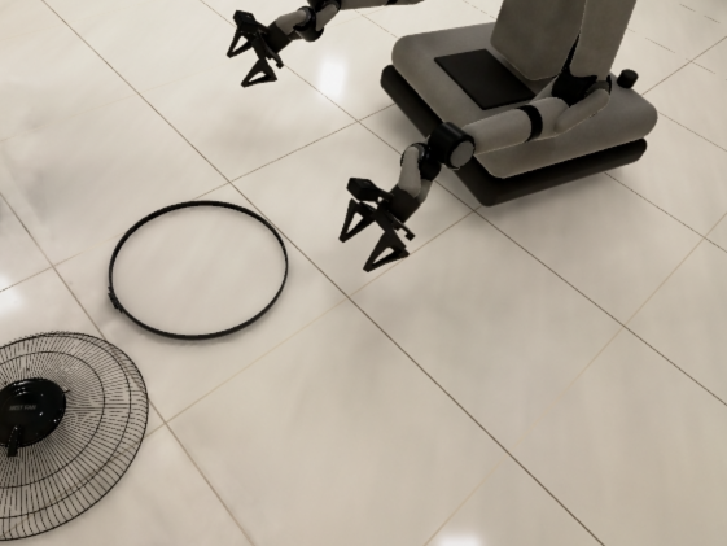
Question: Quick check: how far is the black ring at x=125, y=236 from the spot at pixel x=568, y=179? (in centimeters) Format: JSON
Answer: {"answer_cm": 95.6}

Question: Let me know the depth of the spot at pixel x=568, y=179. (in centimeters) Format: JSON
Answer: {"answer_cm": 122.4}

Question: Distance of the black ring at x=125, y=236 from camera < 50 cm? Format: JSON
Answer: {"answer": false}

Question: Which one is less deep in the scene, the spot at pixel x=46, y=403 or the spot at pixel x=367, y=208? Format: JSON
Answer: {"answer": "spot at pixel x=46, y=403"}

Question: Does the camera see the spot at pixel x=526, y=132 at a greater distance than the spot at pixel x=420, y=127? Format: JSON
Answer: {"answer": false}

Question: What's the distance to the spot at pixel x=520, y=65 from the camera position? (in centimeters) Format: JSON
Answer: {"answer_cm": 116.5}

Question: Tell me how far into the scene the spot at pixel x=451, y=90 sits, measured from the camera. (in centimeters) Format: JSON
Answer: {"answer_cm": 116.8}

